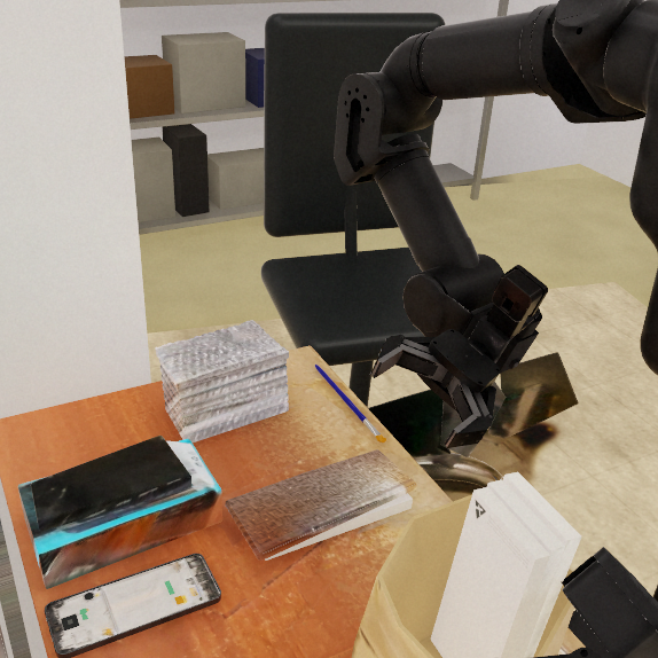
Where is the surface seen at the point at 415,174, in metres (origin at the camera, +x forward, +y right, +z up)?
(1.019, 0.110, 0.195)

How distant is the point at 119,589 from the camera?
31.14 inches

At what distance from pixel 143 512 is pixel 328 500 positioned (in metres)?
0.200

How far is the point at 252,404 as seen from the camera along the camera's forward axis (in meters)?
1.031

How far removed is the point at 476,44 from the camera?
884 millimetres

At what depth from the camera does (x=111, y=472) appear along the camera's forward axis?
85.2 cm

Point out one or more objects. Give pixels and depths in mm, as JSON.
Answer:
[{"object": "opened phone chassis", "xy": [134, 611], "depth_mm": 769}, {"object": "white box", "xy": [482, 596], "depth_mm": 674}, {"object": "black rectangular slab", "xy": [138, 468], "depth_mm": 860}]

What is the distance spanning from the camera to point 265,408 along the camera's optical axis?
104.2 centimetres

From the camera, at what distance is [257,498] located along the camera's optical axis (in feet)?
2.903

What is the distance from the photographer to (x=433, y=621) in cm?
75.6

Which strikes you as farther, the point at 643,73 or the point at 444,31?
the point at 444,31

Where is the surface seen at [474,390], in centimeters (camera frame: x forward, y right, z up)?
(88.3, 16.0, -6.8)

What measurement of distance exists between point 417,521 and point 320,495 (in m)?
0.211

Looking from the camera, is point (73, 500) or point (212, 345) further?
point (212, 345)

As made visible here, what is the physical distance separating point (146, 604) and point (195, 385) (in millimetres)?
278

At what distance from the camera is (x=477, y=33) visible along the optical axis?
886 millimetres

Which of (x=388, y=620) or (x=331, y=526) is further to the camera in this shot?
(x=331, y=526)

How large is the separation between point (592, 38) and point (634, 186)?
0.145 m
